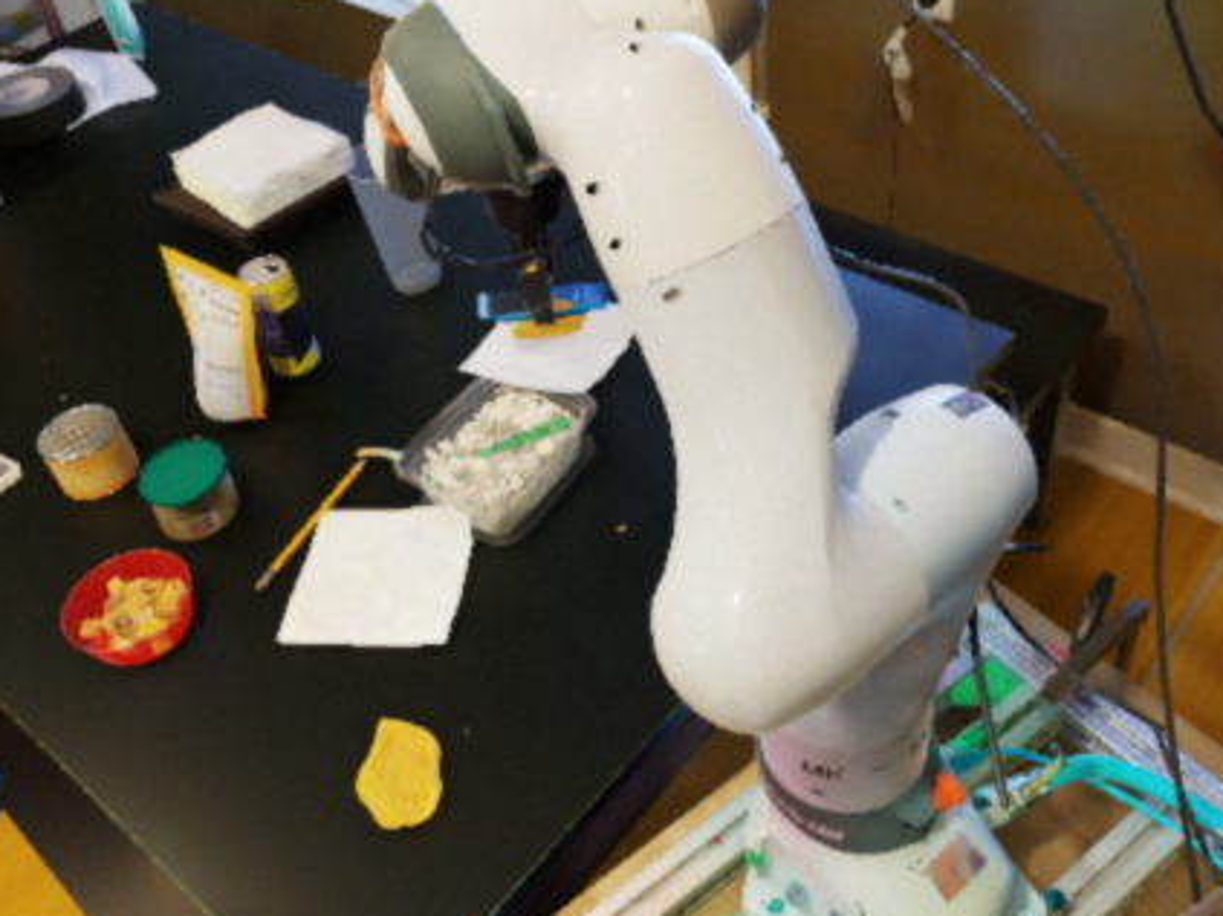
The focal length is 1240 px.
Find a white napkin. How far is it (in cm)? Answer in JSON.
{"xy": [362, 596], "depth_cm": 119.0}
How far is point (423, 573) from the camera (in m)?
1.200
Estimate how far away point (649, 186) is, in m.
0.589
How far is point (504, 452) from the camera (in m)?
1.262
